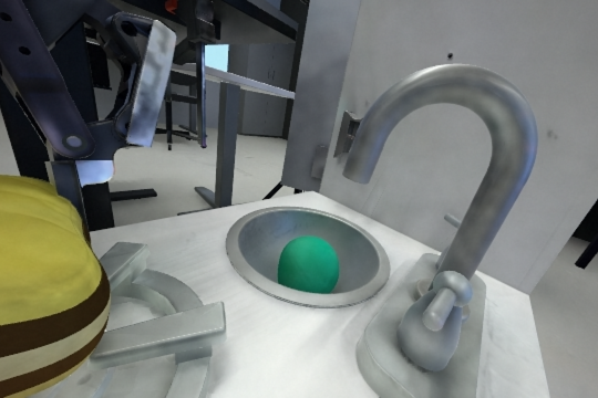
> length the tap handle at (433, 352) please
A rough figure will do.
5 centimetres
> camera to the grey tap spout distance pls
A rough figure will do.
12 centimetres
